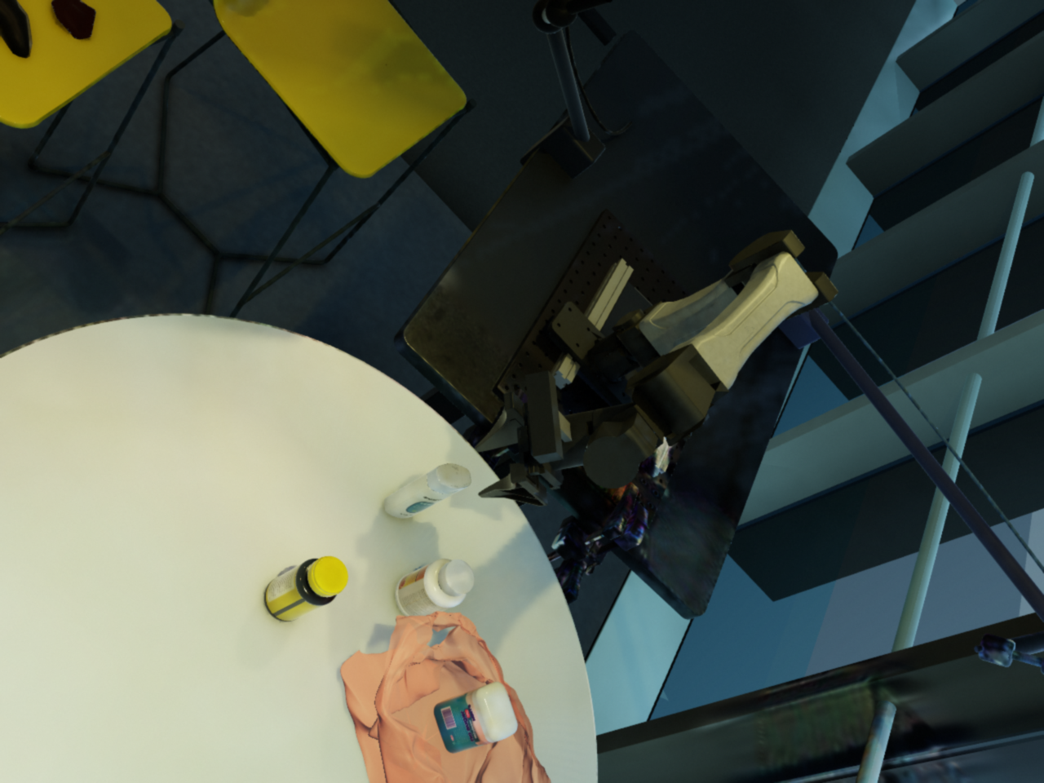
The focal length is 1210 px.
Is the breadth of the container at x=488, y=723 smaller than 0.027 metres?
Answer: no
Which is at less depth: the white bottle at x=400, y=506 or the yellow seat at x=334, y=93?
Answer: white bottle
